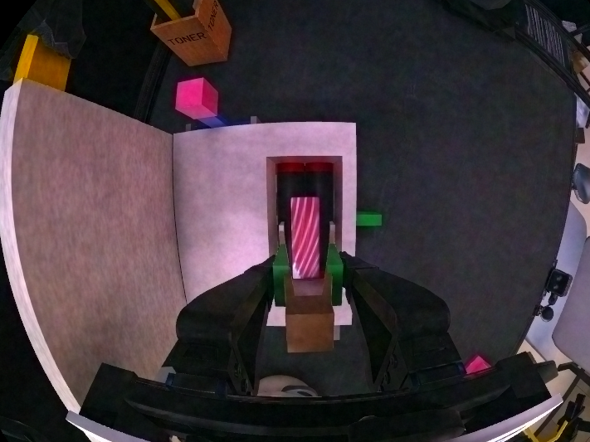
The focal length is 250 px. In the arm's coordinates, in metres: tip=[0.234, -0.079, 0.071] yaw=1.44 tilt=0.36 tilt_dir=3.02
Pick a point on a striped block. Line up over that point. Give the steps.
Striped block: at (308, 245)
Spot straight below the gripper: (307, 233)
Offset right in the image ≈ 0.000 m
Offset up in the image ≈ -0.011 m
Image right, in the arm's axes = (cos(yaw), sin(yaw)) = (cos(1.44), sin(1.44)) = (0.130, 0.991)
Image up, in the arm's axes = (-sin(yaw), cos(yaw)) = (-0.991, 0.130)
Move = offset right × image right + offset up × image up = 0.000 × (0.130, 0.991) + (-0.011) × (-0.991, 0.130) = (0.011, -0.001) m
New position = tip + move = (0.234, -0.079) + (0.011, -0.001) = (0.245, -0.080) m
Length of the move = √(0.011² + (-0.001)²) = 0.011 m
Lined up before moving (within 0.02 m)? 0.011 < 0.02, so yes
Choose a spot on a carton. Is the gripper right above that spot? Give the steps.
Carton: at (208, 29)
Spot straight below the gripper: (307, 233)
Offset right in the image ≈ -0.104 m
Offset up in the image ≈ 0.223 m
Image right, in the arm's axes = (cos(yaw), sin(yaw)) = (cos(1.44), sin(1.44)) = (0.130, 0.991)
Image up, in the arm's axes = (-sin(yaw), cos(yaw)) = (-0.991, 0.130)
Move = offset right × image right + offset up × image up = -0.104 × (0.130, 0.991) + 0.223 × (-0.991, 0.130) = (-0.235, -0.074) m
New position = tip + move = (0.234, -0.079) + (-0.235, -0.074) = (-0.001, -0.153) m
Length of the move = √((-0.235)² + (-0.074)²) = 0.246 m
Lined up (within 0.02 m)? 0.246 ≥ 0.02, so no
